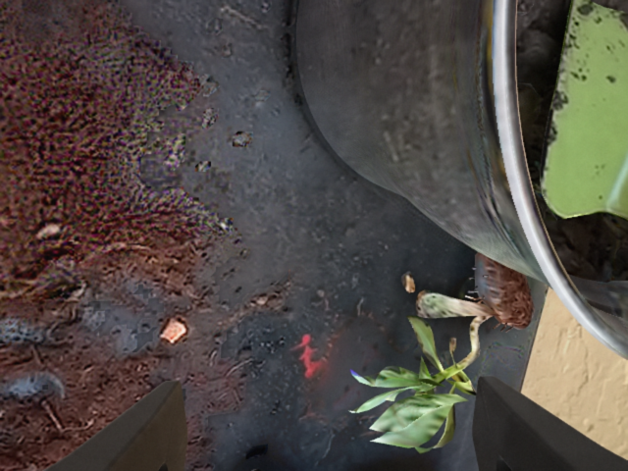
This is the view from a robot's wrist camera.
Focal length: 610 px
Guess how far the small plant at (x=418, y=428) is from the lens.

Roughly 38.7 cm from the viewpoint.

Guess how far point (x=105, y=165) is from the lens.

Roughly 32.7 cm from the viewpoint.

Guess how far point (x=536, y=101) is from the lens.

Roughly 26.4 cm from the viewpoint.

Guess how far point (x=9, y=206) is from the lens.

Roughly 31.3 cm from the viewpoint.

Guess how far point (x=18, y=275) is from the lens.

Roughly 32.2 cm from the viewpoint.

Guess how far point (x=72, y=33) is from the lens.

Roughly 30.5 cm from the viewpoint.

